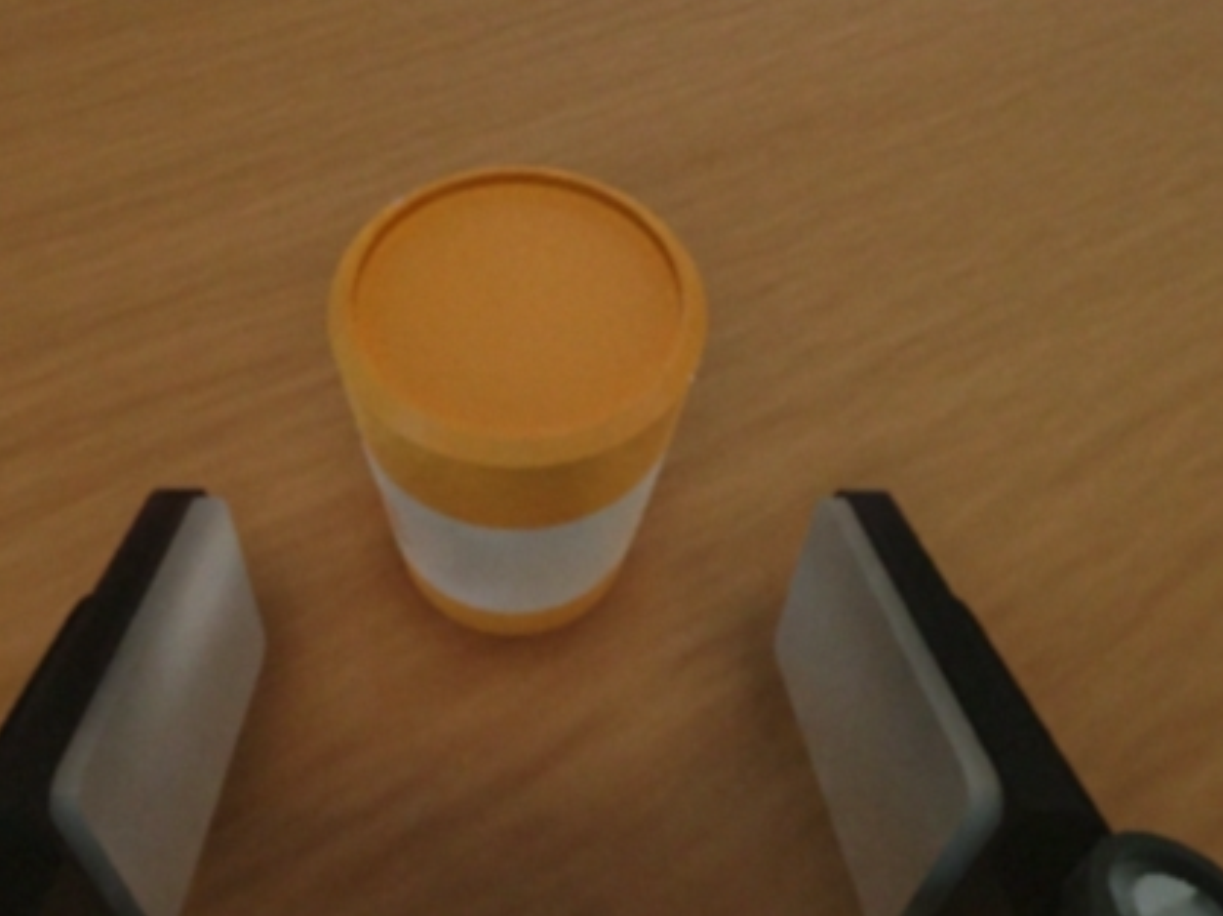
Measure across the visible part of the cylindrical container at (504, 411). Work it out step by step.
Actual span ≈ 3.9 cm
Opposite edges: (366, 447), (704, 334)
Apparent span = √((704 - 366)² + (447 - 334)²) = 356 px
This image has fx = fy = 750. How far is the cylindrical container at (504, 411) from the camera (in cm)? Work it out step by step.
Distance from the camera = focal length · actual span / apparent span = 750 · 3.9 / 356 = 8.2 cm
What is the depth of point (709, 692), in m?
0.126
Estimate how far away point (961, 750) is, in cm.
6.3
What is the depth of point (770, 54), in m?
0.215
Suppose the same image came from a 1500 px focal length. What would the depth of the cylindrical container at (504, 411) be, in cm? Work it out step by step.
Distance from the camera = focal length · actual span / apparent span = 1500 · 3.9 / 356 = 16.4 cm
